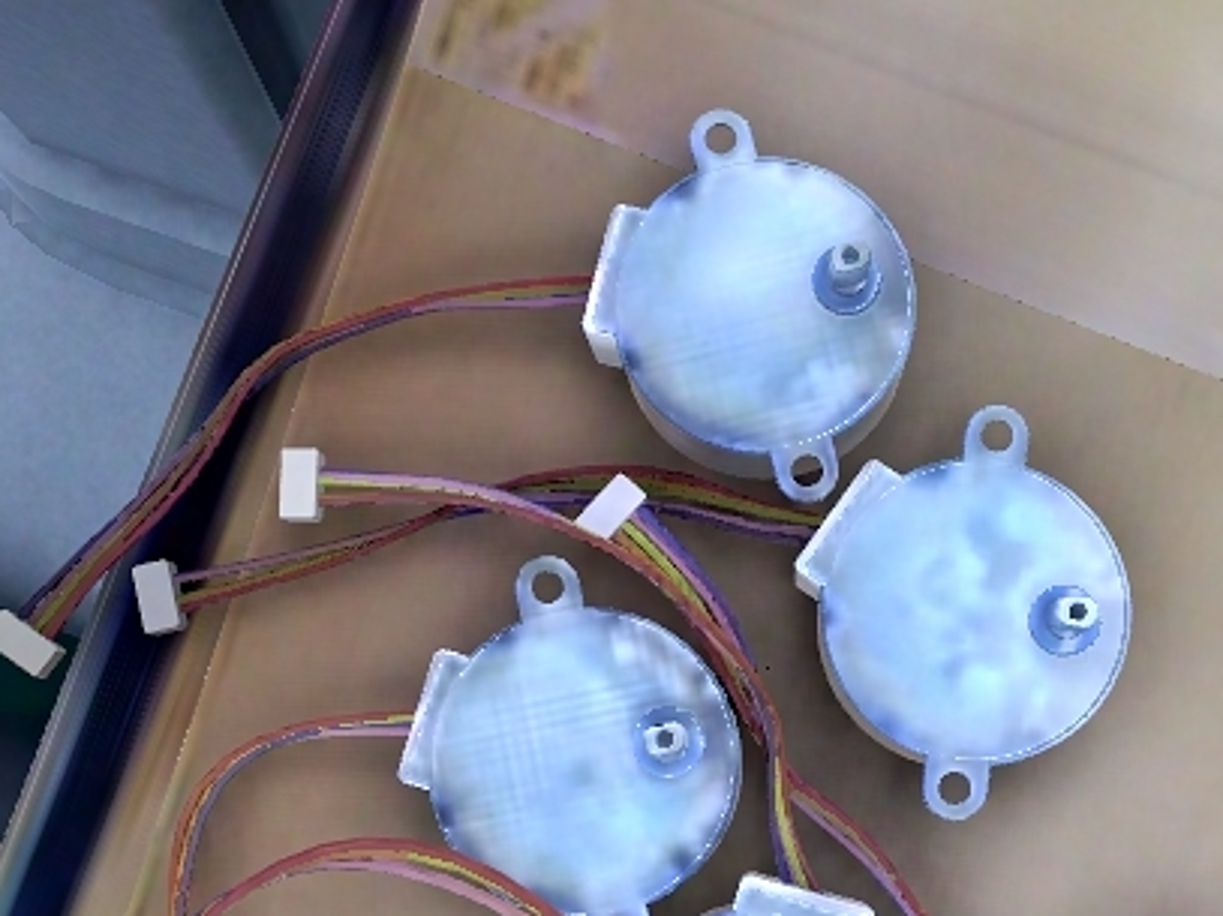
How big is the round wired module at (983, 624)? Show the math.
Real size ≈ 4.0 cm
Edges: (859, 473), (1072, 733)
Size in pixels = √((1072 − 859)² + (733 − 473)²) = 336 px
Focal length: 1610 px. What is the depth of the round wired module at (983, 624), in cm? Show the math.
Distance = focal length × real size / size in pixels = 1610 × 4.0 / 336 = 19.2 cm
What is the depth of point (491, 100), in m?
0.22
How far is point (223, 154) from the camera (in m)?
0.55
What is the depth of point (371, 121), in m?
0.22
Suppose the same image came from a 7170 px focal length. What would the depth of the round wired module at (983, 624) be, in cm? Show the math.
Distance = focal length × real size / size in pixels = 7170 × 4.0 / 336 = 85.4 cm
